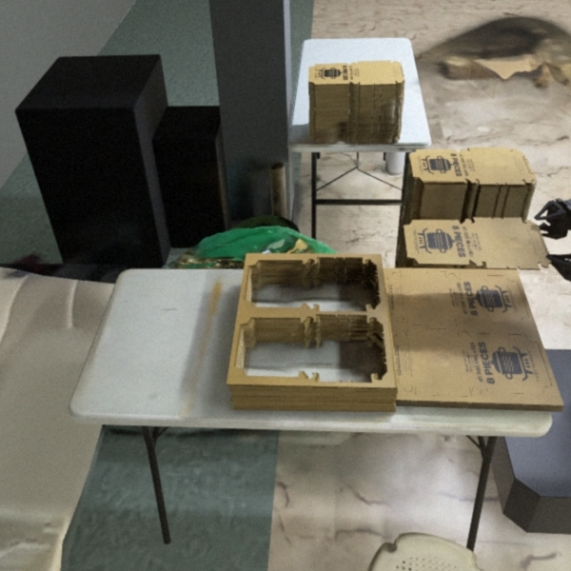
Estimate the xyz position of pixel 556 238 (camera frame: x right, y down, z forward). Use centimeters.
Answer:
(77.3, -13.5, 186.0)

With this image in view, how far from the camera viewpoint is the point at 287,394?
1.589 m

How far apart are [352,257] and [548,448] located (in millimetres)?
897

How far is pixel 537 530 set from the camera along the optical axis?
2108mm

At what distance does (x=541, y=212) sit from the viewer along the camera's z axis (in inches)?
72.08

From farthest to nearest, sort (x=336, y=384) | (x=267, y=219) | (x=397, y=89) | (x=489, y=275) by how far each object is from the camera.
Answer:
(x=267, y=219)
(x=397, y=89)
(x=489, y=275)
(x=336, y=384)

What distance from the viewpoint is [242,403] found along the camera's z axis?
1.615 metres

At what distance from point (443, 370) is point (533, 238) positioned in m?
0.460

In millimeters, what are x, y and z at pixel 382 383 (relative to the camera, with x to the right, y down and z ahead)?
(230, 232, 1556)

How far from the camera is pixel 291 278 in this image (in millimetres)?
1967

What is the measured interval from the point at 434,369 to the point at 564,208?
614 mm

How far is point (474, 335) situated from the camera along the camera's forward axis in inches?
69.69

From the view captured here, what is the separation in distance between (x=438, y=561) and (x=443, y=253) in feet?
2.569

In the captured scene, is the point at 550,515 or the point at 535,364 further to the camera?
the point at 550,515

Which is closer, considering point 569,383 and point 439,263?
point 439,263

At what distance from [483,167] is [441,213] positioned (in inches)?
8.04

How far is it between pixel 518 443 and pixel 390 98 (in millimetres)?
1335

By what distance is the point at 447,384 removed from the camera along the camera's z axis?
1.645m

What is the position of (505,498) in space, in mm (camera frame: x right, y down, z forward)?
(707, 682, 2128)

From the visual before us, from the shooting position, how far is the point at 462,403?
5.272 feet

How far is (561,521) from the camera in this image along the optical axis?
206.7 cm

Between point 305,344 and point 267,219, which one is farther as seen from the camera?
point 267,219

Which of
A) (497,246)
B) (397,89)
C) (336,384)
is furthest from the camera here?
(397,89)
